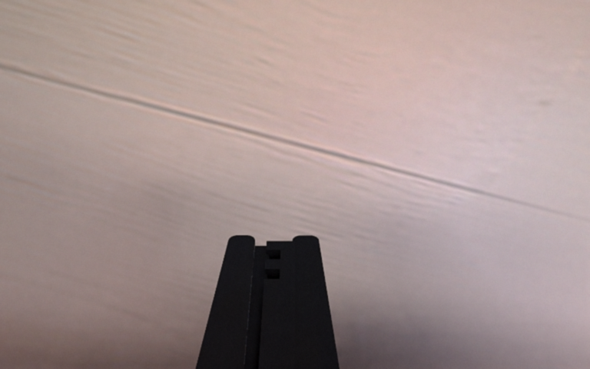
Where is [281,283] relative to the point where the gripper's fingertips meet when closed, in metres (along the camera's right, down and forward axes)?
(0.001, -0.002, -0.012)

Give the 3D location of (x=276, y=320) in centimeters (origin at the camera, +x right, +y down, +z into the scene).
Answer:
(-0.2, 1.6, 7.3)

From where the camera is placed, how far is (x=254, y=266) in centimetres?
8.2

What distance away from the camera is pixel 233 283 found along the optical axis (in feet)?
0.258

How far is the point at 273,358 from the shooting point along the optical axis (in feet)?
0.223

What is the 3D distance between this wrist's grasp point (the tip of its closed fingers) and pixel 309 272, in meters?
0.012

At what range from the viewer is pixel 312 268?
0.081 metres

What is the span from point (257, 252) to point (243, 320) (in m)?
0.014

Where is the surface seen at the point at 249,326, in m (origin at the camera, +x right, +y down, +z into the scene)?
(-0.005, 0.017, 0.073)

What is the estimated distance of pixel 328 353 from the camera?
69 mm

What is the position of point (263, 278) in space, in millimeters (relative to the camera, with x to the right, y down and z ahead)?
(-4, 12, 80)

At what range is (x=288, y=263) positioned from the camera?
0.268 ft

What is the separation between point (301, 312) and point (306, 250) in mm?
12

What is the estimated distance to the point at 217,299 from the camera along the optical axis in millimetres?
76

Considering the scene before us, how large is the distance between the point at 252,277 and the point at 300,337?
0.50 inches

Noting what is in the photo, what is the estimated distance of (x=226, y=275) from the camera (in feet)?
0.263

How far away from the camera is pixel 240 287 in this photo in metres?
0.078
